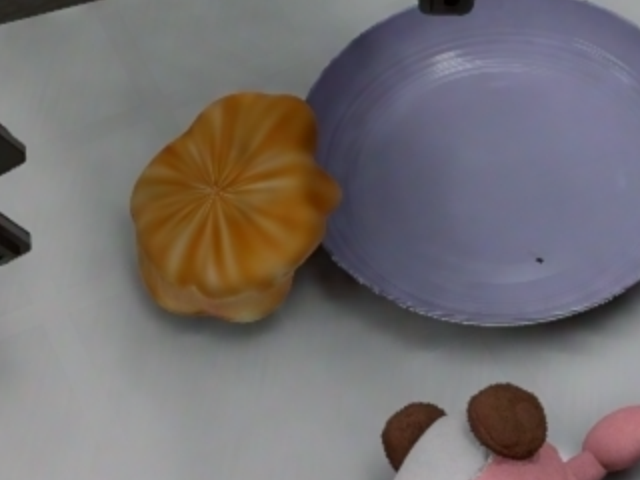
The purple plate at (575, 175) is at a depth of 109.5 cm.
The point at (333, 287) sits 107.7 cm from the camera.
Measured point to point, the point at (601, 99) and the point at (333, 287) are 16.4 cm apart.
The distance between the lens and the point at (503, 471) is 92.0 cm.
